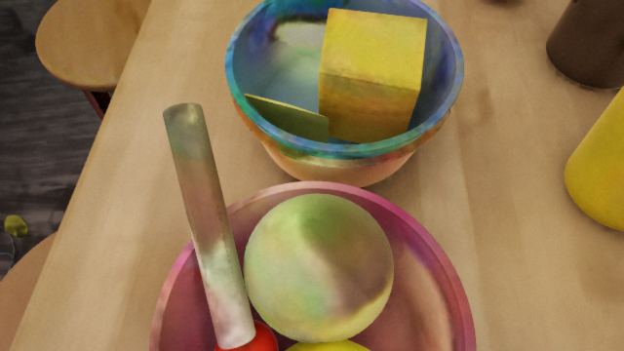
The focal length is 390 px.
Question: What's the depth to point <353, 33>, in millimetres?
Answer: It's 194 mm away.

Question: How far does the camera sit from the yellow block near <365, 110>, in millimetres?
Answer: Roughly 201 mm.

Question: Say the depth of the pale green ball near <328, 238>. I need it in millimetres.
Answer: The pale green ball near <328, 238> sits about 143 mm away.

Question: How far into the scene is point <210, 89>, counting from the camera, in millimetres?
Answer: 273 mm from the camera.

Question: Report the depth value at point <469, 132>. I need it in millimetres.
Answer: It's 251 mm away.

